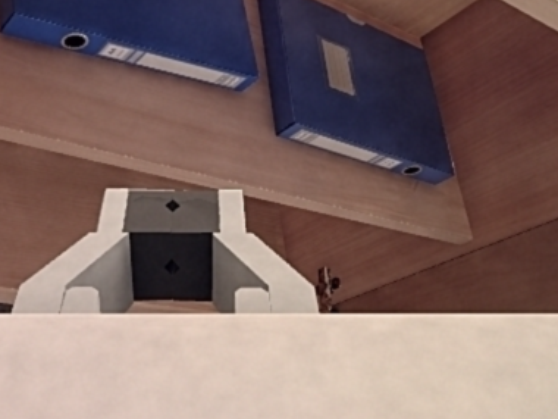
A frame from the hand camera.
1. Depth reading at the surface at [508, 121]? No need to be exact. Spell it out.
one hundred thirteen centimetres
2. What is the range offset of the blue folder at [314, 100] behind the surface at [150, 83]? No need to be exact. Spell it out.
thirteen centimetres
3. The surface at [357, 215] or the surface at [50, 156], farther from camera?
the surface at [50, 156]
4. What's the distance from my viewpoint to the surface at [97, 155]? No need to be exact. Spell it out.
seventy-four centimetres
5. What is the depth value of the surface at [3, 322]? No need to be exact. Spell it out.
eleven centimetres
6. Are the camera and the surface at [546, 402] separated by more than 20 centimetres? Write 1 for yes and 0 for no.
0
